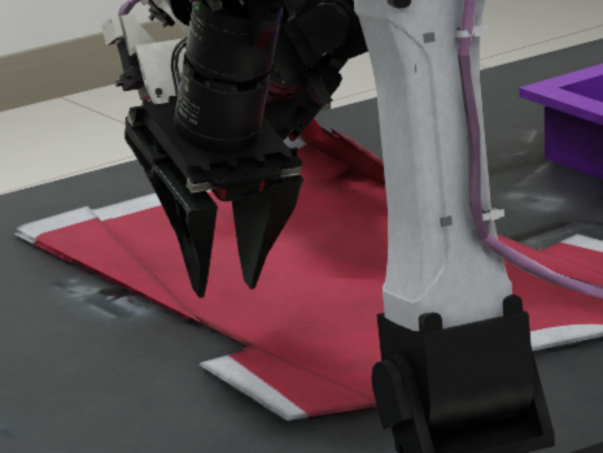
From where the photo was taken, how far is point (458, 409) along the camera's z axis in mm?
1752

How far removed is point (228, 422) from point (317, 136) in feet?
1.47

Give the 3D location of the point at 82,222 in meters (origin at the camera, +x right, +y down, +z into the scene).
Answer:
(-0.168, -0.003, 2.386)

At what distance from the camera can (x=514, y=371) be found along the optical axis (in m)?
1.76

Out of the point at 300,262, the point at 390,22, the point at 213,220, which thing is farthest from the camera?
the point at 300,262

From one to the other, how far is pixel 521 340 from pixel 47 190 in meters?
0.81

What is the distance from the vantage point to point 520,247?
231.3cm

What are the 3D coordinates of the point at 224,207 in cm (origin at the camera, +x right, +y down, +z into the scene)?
(-5.9, -1.5, 242.0)

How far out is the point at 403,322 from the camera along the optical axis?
1.75 metres

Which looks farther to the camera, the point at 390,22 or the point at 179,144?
the point at 179,144

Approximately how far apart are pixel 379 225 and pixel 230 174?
36.9cm

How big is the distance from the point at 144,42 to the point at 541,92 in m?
0.48

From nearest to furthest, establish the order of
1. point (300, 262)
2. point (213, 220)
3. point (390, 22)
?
point (390, 22) → point (213, 220) → point (300, 262)

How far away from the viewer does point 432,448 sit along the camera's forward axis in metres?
1.75

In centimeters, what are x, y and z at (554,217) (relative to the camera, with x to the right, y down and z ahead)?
(19.3, -0.7, 238.4)

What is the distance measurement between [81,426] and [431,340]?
0.39 metres

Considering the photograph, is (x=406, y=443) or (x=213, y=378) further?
(x=213, y=378)

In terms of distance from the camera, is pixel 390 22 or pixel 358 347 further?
pixel 358 347

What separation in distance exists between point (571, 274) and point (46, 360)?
0.39m

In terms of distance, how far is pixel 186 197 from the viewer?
2.02 m

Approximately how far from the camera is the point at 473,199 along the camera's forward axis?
1725 mm

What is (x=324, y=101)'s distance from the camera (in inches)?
88.01

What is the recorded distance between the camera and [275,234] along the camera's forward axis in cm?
205.9
